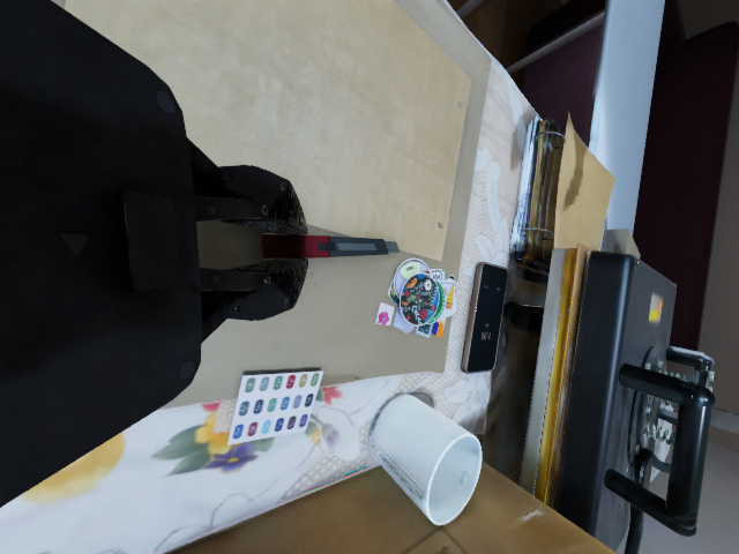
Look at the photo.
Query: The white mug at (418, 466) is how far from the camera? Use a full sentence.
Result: The depth at the white mug at (418, 466) is 22.0 cm.
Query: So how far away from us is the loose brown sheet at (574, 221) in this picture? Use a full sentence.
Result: Looking through the camera, the loose brown sheet at (574, 221) is about 47.2 cm away.
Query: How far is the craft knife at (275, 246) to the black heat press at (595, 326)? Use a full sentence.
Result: Measured in 3D, the distance from the craft knife at (275, 246) to the black heat press at (595, 326) is 35.1 cm.
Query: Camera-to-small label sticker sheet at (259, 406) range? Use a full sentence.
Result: The distance between the lens and the small label sticker sheet at (259, 406) is 20.2 cm.
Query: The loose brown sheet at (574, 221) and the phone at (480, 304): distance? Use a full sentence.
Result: The direct distance between the loose brown sheet at (574, 221) and the phone at (480, 304) works out to 28.5 cm.
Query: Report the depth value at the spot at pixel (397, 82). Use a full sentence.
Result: Measured from the camera, the spot at pixel (397, 82) is 25.6 cm away.
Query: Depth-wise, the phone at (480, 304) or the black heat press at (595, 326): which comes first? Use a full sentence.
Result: Comparing how far the phone at (480, 304) and the black heat press at (595, 326) are from the camera, the nearer is the black heat press.
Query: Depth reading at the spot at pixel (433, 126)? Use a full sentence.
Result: From the lens, the spot at pixel (433, 126) is about 28.9 cm away.
